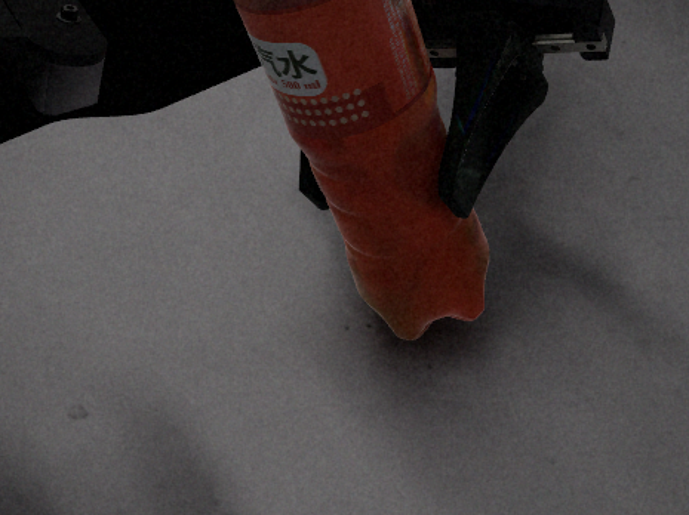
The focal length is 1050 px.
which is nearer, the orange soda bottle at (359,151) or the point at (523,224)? the orange soda bottle at (359,151)
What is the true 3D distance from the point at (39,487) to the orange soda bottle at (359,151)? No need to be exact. about 0.20m
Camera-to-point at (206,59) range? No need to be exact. about 1.14m
